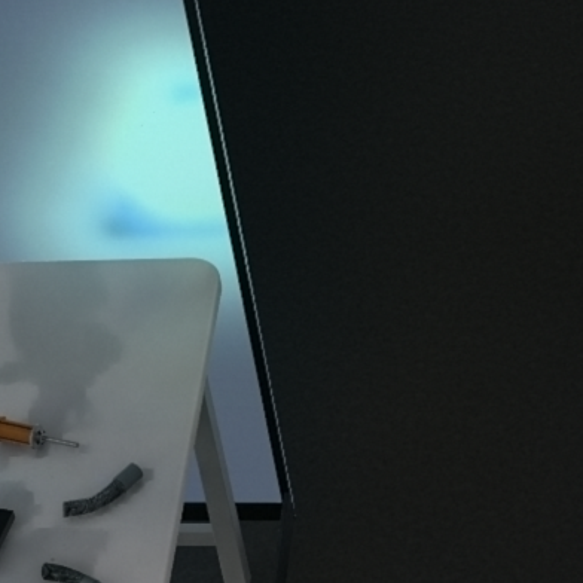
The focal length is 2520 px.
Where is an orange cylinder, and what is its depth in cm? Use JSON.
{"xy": [3, 424], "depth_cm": 386.4}
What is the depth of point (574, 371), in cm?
476.1
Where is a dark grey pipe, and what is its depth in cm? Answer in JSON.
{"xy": [78, 582], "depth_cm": 361.9}
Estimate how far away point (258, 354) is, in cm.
434.2
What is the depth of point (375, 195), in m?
5.230
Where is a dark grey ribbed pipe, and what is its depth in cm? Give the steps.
Position in the image: (76, 507)
Edge pixels: (62, 516), (142, 470)
Span in the image = √((142 - 62)² + (516 - 470)²) = 92 px
True span ≈ 13.8 cm
Distance = focal length × true span / span in the image = 2520 × 13.8 / 92 = 378.0 cm
